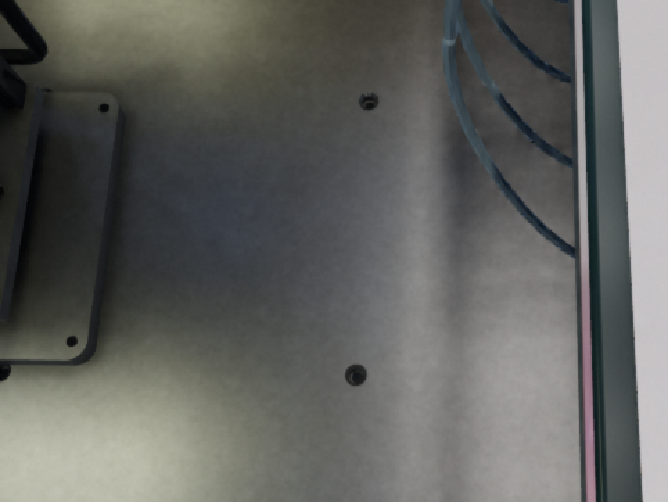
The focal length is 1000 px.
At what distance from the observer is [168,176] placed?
0.644 metres

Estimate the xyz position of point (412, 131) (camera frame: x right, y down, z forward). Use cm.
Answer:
(5.0, -7.6, 63.5)

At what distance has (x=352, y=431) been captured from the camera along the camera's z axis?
1.900 feet

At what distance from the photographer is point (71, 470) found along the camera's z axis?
59.2 centimetres

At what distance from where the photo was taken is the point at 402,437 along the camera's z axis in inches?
22.62

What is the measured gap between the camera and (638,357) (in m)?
0.184

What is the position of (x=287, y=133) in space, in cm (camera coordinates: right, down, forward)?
(-2.8, -7.4, 64.4)

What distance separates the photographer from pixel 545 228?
35.7 cm

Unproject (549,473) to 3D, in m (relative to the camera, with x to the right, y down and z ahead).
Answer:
(0.122, 0.126, 0.557)

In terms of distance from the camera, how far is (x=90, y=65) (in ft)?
2.217

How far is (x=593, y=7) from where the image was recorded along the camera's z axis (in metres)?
0.211

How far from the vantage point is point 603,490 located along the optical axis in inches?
7.05
